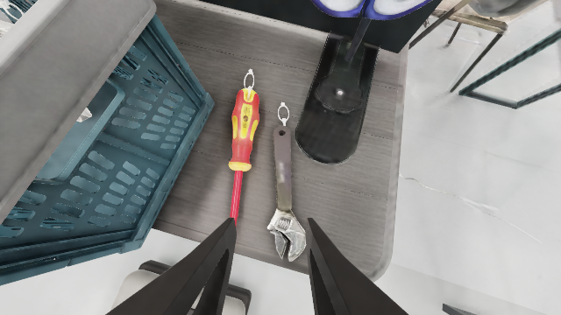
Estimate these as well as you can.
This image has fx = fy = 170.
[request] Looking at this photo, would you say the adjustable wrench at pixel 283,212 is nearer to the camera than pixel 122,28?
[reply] no
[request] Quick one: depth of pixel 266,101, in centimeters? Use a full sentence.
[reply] Pixel 266,101 is at a depth of 24.0 cm.
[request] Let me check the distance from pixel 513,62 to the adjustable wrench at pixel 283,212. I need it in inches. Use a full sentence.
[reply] The estimated distance from the adjustable wrench at pixel 283,212 to pixel 513,62 is 54.2 in.
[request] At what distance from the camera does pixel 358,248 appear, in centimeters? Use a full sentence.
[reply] The camera sees pixel 358,248 at a depth of 19.4 cm.
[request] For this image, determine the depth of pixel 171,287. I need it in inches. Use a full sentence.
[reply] Relative to the camera, pixel 171,287 sits at a depth of 1.9 in.
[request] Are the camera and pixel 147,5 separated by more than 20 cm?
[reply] no
